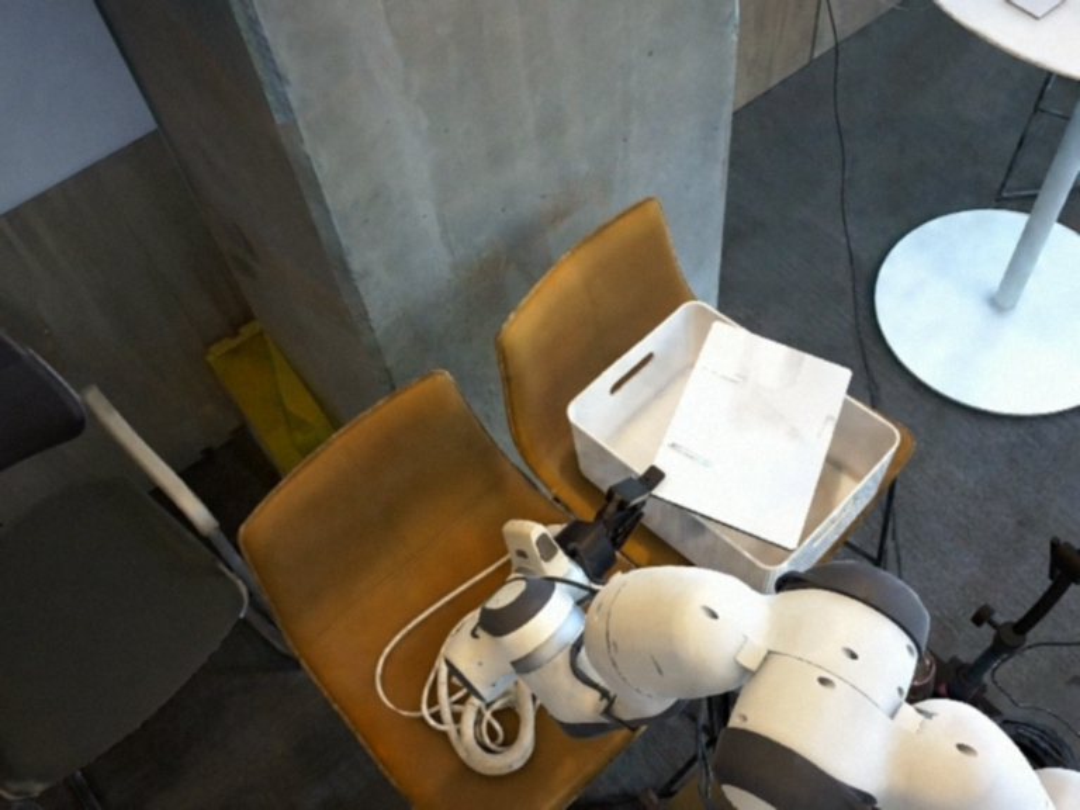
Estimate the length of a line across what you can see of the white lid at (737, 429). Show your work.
Real size ≈ 19.7 cm
Endpoints: (677, 407), (823, 461)
Apparent size = sqrt((823 - 677)^2 + (461 - 407)^2) = 156 px
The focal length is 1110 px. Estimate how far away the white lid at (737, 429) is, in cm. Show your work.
Distance = focal length * real size / apparent size = 1110 * 19.7 / 156 = 140.2 cm
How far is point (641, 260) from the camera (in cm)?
167.2
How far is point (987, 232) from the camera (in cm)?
276.3
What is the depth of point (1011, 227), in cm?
276.5
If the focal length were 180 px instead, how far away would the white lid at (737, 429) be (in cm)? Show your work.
Distance = focal length * real size / apparent size = 180 * 19.7 / 156 = 22.7 cm
